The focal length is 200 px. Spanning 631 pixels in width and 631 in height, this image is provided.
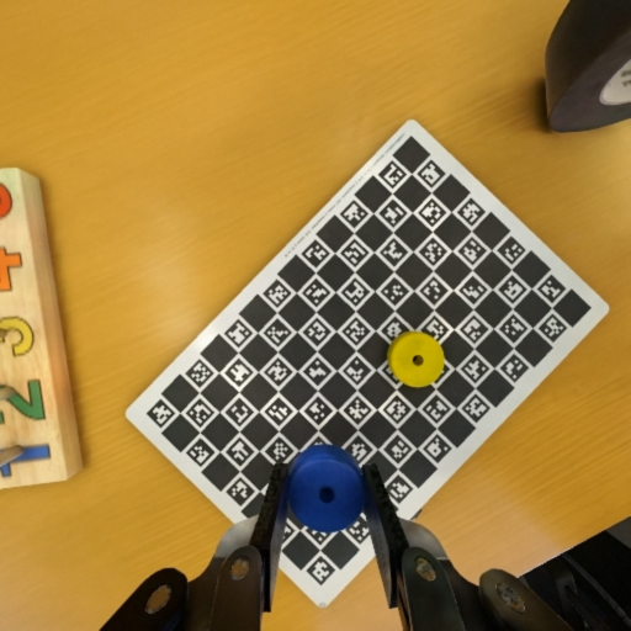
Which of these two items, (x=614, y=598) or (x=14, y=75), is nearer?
(x=14, y=75)

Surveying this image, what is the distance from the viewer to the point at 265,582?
64mm

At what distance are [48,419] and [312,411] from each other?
0.18m

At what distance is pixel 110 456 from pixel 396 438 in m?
0.22

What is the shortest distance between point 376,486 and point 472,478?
0.483 ft

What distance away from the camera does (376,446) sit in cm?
14.1

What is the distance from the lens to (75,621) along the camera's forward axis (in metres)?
0.15

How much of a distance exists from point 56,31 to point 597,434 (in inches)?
20.70

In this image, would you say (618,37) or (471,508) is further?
(471,508)

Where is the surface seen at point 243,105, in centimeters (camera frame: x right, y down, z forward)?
(-5.4, -15.6, 14.6)

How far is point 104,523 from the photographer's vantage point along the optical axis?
15.1cm

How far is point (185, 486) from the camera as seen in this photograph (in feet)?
0.50

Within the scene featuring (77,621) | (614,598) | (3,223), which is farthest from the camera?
(614,598)

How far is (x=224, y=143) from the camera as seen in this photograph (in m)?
0.15

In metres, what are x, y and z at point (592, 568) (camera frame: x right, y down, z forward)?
(0.370, 0.339, 0.262)

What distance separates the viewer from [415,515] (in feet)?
0.49

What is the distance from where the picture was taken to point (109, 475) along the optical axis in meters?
0.15
